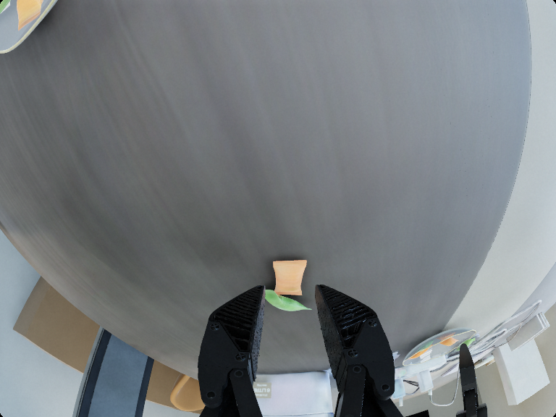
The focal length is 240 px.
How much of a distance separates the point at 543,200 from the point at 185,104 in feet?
1.098

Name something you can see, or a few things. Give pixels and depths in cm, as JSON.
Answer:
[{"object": "green candy", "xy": [283, 301], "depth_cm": 18.9}, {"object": "clear glass dish", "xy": [440, 348], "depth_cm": 35.6}, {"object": "cables", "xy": [508, 320], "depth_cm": 37.2}, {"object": "orange candy", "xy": [289, 274], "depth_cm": 17.4}]

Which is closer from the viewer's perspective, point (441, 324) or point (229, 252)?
point (229, 252)

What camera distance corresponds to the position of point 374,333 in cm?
10.3

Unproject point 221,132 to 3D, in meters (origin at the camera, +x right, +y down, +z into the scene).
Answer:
(-0.029, -0.039, 0.116)

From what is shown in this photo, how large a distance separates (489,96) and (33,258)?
1.660 feet

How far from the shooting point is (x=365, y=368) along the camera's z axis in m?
0.084

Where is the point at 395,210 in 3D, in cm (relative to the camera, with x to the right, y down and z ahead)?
(8.0, 0.1, 14.8)

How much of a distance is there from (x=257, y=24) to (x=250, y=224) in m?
0.117

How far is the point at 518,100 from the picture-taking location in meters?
0.090

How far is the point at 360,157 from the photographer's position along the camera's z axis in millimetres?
125

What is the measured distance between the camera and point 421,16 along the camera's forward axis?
0.074 meters

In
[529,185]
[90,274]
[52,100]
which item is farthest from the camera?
[90,274]

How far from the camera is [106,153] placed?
0.395 feet

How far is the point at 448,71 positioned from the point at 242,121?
11.6 centimetres

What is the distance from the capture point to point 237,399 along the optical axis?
2.78 inches

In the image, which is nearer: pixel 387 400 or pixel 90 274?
pixel 387 400

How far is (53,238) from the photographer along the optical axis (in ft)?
0.565
